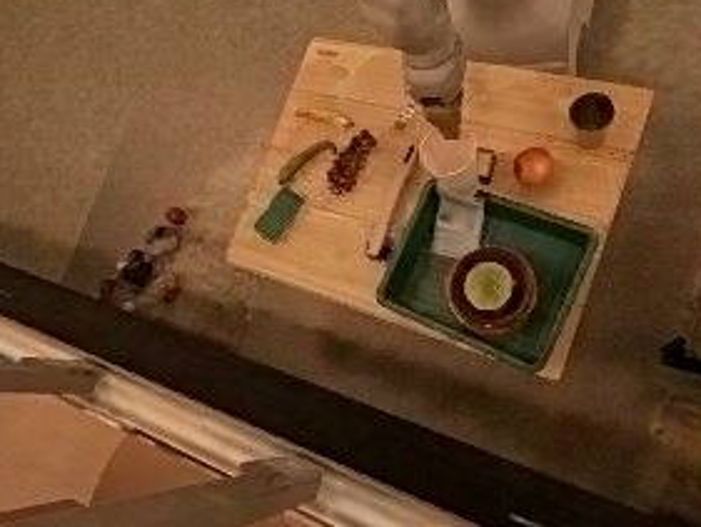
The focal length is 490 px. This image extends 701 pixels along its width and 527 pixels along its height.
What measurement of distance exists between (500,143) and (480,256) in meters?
0.265

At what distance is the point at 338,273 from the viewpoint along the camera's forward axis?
41.92 inches

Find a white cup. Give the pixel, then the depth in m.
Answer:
(455, 176), 0.765 m

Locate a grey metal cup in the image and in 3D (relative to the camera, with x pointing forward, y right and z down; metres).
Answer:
(582, 111), at (0.883, 0.431, -0.283)

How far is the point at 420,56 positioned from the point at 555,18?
753mm

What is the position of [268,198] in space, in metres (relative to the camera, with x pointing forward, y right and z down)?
(1.190, -0.185, -0.149)

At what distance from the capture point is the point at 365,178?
1098 mm

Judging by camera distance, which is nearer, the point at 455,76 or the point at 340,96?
the point at 455,76

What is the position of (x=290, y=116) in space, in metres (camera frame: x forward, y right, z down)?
(1.227, -0.137, -0.350)

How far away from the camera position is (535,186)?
2.989 ft

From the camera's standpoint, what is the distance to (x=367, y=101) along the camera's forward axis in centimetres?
114.8

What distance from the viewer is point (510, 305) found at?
87.4 centimetres

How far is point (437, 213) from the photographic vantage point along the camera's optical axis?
0.985 m

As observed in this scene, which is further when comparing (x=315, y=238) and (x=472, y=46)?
(x=472, y=46)

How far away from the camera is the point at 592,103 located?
2.839 ft

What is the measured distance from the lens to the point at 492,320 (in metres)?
0.867

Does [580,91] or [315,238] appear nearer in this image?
[580,91]

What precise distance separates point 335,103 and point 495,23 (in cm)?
45.7

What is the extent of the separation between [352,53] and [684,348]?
105.9 centimetres
